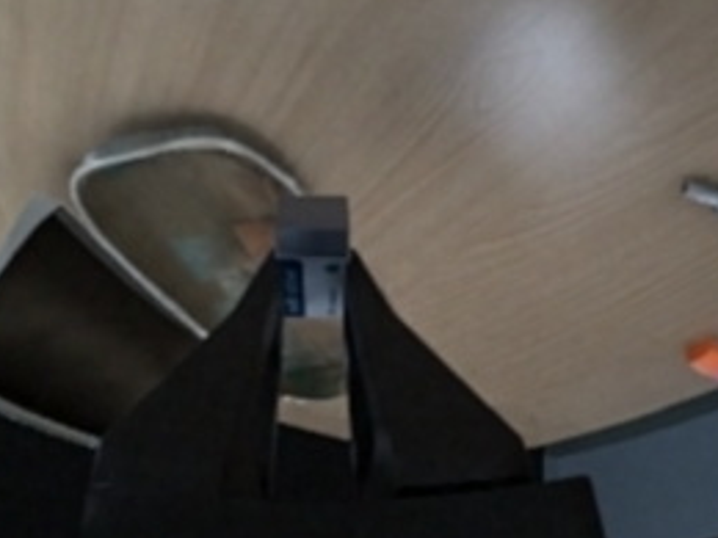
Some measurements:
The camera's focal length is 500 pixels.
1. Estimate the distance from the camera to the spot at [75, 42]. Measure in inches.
5.7
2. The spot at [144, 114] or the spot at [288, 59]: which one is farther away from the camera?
spot at [144, 114]
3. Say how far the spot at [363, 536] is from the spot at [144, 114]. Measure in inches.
6.7
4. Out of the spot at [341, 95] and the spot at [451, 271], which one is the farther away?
spot at [451, 271]
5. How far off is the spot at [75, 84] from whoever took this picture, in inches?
6.4
